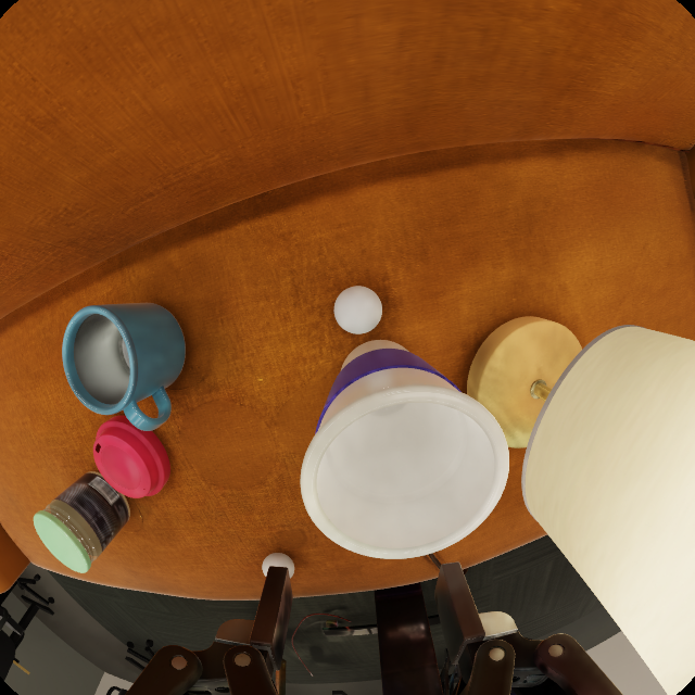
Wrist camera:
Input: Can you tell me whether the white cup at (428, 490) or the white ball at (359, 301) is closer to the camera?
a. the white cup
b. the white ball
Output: a
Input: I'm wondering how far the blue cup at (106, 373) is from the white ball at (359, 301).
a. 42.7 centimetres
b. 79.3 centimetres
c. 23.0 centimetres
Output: c
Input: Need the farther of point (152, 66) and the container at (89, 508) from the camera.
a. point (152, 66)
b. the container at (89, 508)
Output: b
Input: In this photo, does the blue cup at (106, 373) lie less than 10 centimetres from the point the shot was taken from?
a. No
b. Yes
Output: a
